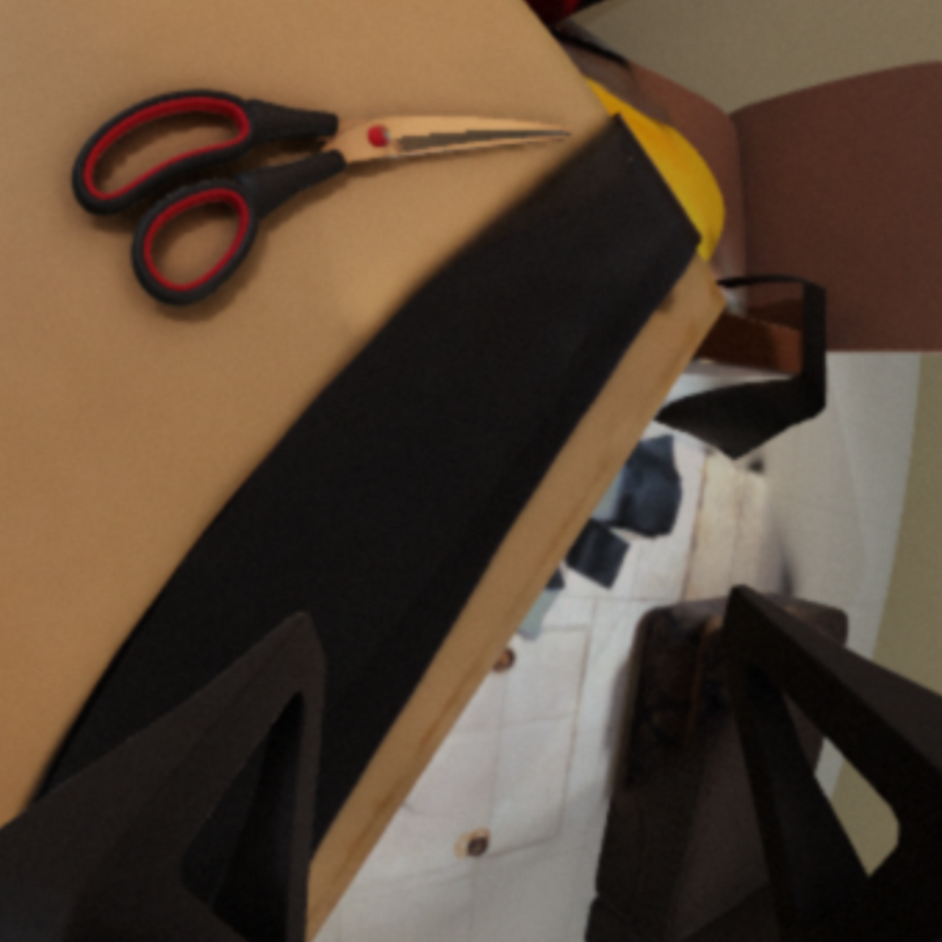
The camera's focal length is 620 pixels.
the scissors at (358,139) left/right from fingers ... Left 5.8 cm
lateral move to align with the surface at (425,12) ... Left 3.5 cm
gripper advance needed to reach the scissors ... 18.6 cm
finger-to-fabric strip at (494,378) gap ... 18.3 cm
